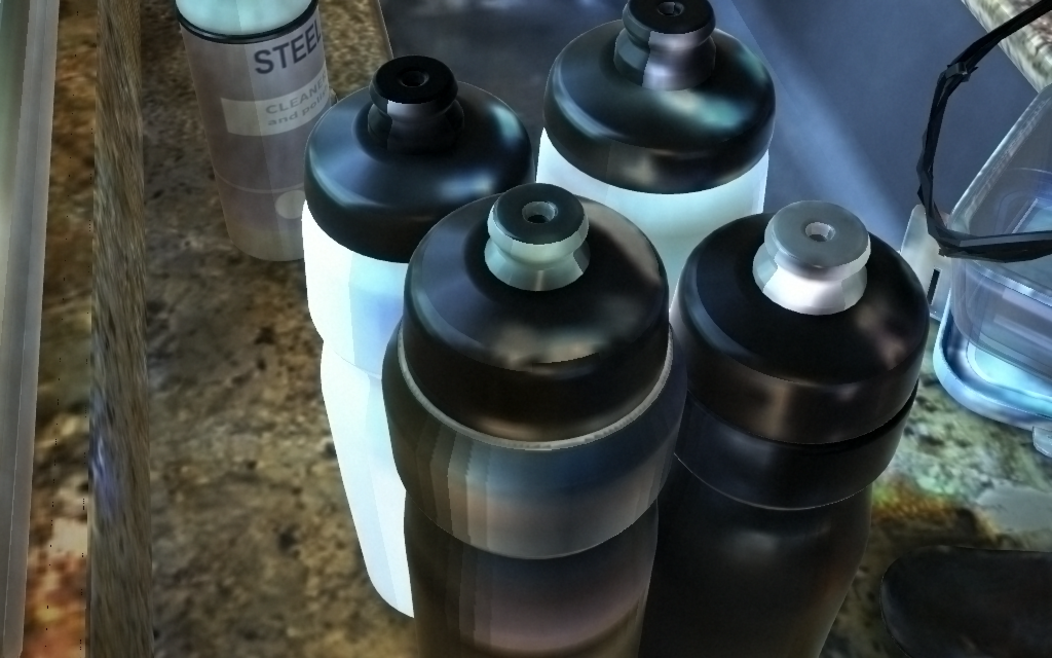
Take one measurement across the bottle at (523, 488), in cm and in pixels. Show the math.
Physical size ≈ 6.1 cm
Opposite edges: (403, 486), (659, 492)
Size in pixels = sqrt((659 - 403)^2 + (492 - 486)^2) = 256 px
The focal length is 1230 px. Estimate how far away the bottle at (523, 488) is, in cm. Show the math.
Depth = focal length * physical size / size in pixels = 1230 * 6.1 / 256 = 29.3 cm
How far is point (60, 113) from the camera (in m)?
0.54
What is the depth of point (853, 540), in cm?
36.2
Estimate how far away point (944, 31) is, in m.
0.90
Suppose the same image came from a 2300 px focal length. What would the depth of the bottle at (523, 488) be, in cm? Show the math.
Depth = focal length * physical size / size in pixels = 2300 * 6.1 / 256 = 54.8 cm
